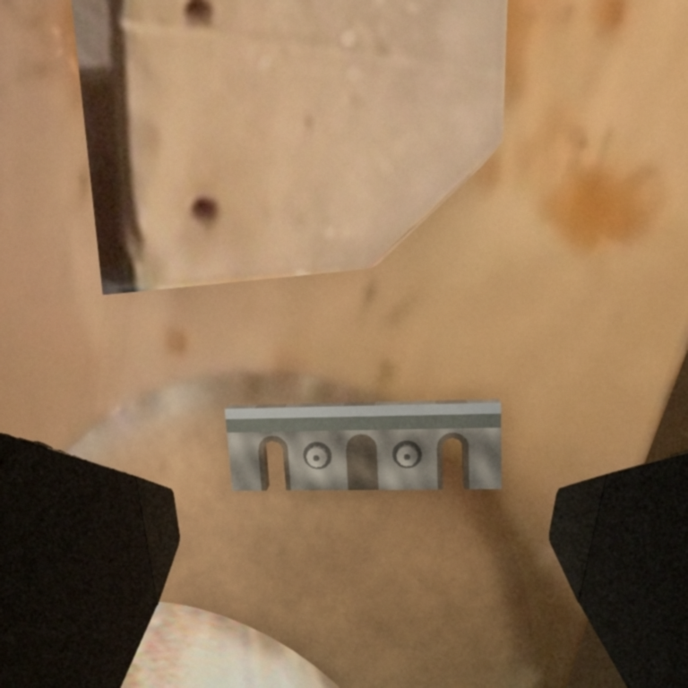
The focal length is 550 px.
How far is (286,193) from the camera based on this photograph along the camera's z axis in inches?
5.08

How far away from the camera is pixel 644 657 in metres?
0.072

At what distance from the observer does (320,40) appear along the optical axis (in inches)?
4.83

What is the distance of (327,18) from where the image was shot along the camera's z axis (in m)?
0.122

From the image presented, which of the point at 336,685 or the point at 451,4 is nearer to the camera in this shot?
the point at 451,4

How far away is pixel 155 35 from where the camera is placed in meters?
0.126

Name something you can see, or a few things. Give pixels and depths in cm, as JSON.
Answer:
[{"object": "grey slotted metal blade", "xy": [411, 438], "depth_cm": 17.0}]

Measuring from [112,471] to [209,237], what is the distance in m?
0.073

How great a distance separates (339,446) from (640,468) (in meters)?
0.109

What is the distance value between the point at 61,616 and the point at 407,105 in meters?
0.113

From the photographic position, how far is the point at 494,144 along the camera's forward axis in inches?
4.83

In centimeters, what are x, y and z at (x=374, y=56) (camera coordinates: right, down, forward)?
(0.7, -6.3, 12.2)

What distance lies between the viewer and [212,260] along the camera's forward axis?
133 mm

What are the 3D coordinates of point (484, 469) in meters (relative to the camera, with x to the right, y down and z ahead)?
(0.043, 0.038, 0.170)

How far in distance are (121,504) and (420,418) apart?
0.107 meters

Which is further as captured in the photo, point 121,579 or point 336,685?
point 336,685

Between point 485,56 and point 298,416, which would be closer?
point 485,56

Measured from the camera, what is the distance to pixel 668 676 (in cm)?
6.7
